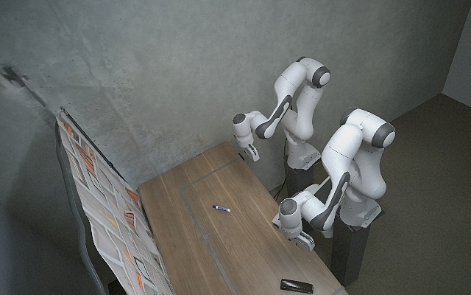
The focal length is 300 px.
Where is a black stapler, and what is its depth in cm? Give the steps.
Pixel: (292, 285)
Edges: (280, 283), (313, 288)
Span in pixels = √((313 − 280)² + (288 − 283)²) = 33 px
True span ≈ 15.4 cm
Distance from the camera = focal length × true span / span in pixels = 300 × 15.4 / 33 = 140.0 cm
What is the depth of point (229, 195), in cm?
190.4
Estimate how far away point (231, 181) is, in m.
1.985
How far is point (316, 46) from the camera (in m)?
2.148
